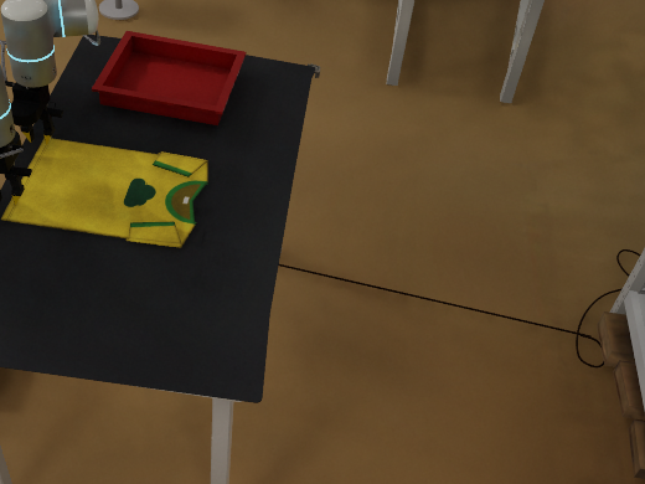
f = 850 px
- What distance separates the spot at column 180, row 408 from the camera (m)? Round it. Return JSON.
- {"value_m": 2.5}
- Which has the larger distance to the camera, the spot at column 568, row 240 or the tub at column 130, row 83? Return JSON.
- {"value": "spot at column 568, row 240"}
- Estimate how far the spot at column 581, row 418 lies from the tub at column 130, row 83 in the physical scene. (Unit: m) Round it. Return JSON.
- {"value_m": 1.7}
